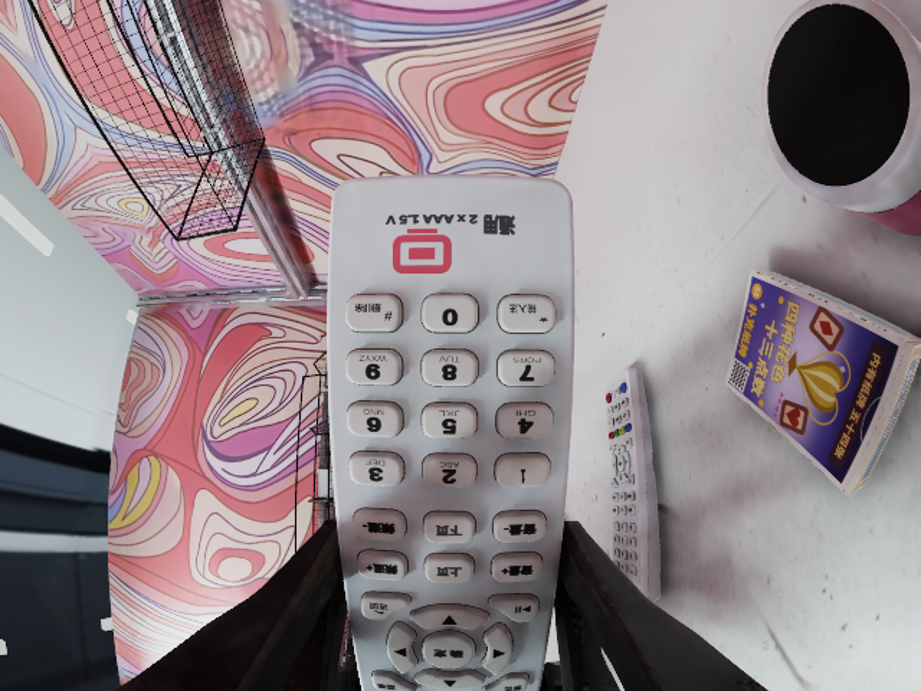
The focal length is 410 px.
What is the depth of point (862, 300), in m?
0.10
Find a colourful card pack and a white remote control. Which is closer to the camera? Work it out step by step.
Colourful card pack: at (813, 386), depth ≈ 11.3 cm
White remote control: at (464, 603), depth ≈ 8.0 cm
Depths: 8.0 < 11.3
Closer to the camera: white remote control
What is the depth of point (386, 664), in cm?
8.1
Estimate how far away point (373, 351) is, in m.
0.08
